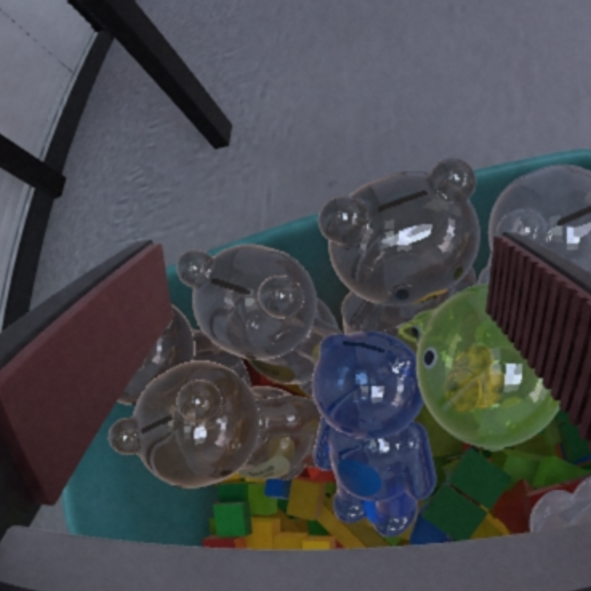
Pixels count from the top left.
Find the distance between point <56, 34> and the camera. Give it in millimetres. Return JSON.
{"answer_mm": 728}
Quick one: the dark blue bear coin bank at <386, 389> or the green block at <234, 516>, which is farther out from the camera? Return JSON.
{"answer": "green block"}
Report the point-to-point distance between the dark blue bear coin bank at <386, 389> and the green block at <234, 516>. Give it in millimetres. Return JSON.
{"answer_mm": 222}
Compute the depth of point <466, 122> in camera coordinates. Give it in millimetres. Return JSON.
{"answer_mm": 516}
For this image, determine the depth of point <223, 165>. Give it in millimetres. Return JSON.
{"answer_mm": 619}
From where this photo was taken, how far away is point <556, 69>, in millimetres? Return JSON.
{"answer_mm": 499}
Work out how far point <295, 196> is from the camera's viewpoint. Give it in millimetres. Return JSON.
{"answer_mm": 561}
